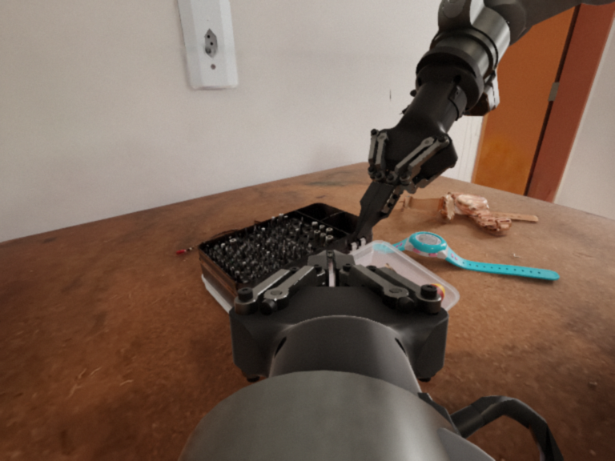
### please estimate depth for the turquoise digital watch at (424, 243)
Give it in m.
I'd estimate 0.32 m.

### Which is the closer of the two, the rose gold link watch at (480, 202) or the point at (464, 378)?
the point at (464, 378)

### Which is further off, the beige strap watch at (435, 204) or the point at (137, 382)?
The beige strap watch at (435, 204) is farther.

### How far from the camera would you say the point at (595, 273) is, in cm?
Close to 30 cm.

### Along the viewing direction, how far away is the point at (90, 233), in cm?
The point at (90, 233) sits about 44 cm away.

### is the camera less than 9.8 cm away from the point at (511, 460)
no

